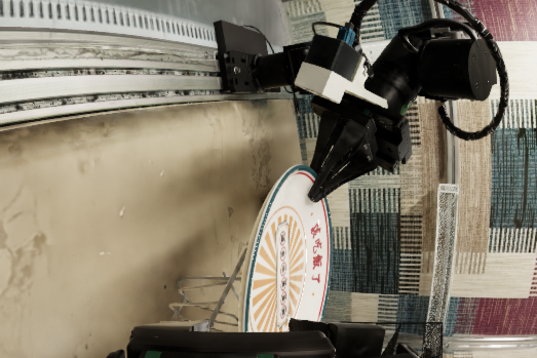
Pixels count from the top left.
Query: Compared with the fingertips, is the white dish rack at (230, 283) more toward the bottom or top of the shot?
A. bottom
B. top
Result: B
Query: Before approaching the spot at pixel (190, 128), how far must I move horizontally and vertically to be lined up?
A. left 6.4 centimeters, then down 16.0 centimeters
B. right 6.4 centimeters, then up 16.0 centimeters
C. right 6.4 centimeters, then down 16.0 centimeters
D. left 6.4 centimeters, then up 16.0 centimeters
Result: D
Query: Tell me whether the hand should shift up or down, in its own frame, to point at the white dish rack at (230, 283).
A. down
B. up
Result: A
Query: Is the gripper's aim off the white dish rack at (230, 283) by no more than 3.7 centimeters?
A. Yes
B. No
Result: A
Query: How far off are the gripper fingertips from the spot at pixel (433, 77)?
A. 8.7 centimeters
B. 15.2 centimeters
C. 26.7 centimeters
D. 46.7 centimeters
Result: C
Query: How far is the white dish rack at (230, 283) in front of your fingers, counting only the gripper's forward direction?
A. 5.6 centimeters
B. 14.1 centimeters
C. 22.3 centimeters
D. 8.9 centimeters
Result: B
